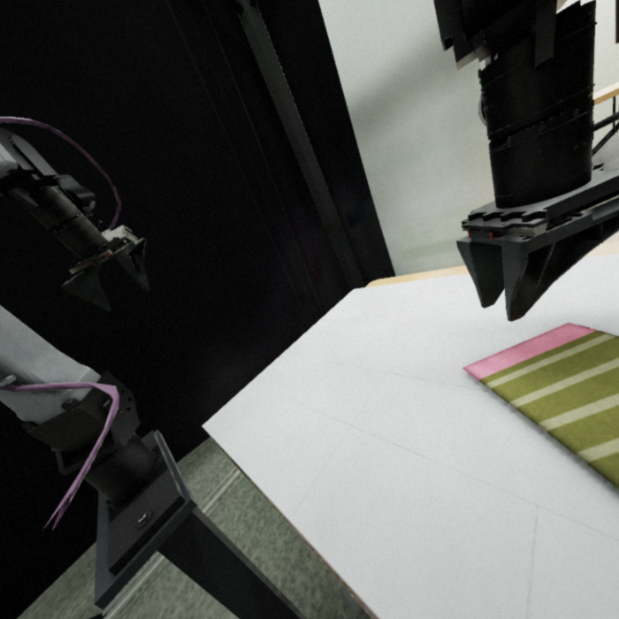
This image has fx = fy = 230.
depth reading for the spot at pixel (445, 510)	16.9 centimeters
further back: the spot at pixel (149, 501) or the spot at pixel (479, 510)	the spot at pixel (149, 501)
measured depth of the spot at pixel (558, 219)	19.0 centimeters
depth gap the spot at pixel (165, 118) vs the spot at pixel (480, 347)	70.8 centimeters
